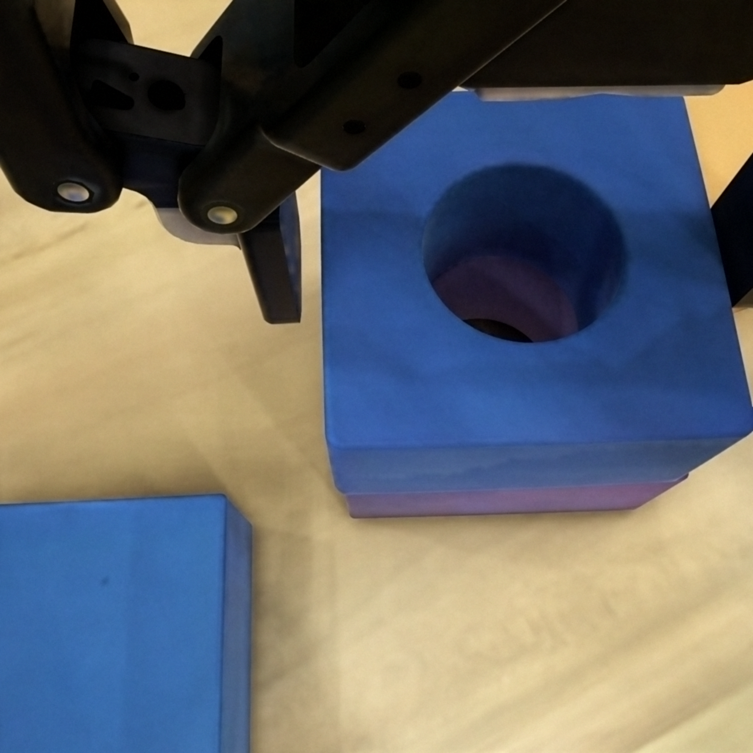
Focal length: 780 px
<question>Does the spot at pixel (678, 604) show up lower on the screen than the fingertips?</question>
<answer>Yes.</answer>
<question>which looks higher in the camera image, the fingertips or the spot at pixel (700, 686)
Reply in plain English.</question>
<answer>In the camera image, the fingertips appear higher than the spot at pixel (700, 686).</answer>
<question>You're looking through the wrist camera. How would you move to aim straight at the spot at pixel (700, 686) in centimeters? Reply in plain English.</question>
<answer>Move 5.3 cm to the right and 7.8 cm down to align with the spot at pixel (700, 686).</answer>
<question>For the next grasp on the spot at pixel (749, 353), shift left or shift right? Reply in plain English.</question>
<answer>Right, no doubt.</answer>
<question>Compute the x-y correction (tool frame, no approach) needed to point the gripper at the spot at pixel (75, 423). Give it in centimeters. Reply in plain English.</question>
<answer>Go 10.9 cm to the left and 1.0 cm down.</answer>
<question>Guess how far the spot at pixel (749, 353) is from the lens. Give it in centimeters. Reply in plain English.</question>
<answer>I'd estimate 22.2 cm.</answer>
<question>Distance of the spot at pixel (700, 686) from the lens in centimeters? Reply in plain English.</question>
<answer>Its depth is about 19.1 cm.</answer>
